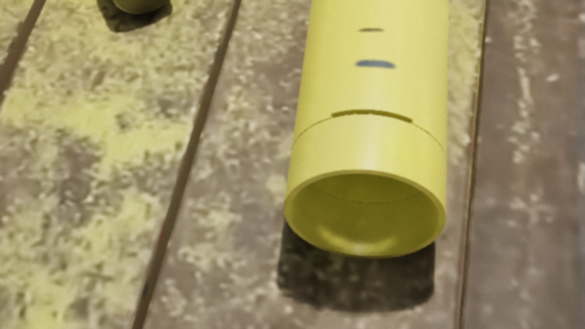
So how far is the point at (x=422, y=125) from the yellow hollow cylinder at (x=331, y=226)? 0.051m.
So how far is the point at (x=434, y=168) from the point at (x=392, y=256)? 0.041m.
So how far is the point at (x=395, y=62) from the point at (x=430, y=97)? 0.016m.
